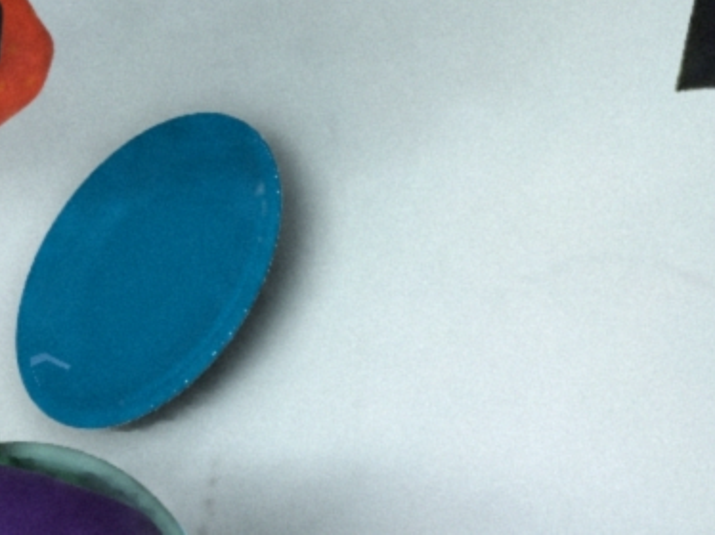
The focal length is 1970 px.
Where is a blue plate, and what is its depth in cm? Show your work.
Position in the image: (138, 258)
Opposite edges: (50, 418), (246, 124)
Size in pixels = sqrt((246 - 50)^2 + (418 - 124)^2) = 353 px
Physical size ≈ 9.8 cm
Depth = focal length * physical size / size in pixels = 1970 * 9.8 / 353 = 54.7 cm
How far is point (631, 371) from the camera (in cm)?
46.3
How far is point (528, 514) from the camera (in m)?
0.458
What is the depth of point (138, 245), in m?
0.573
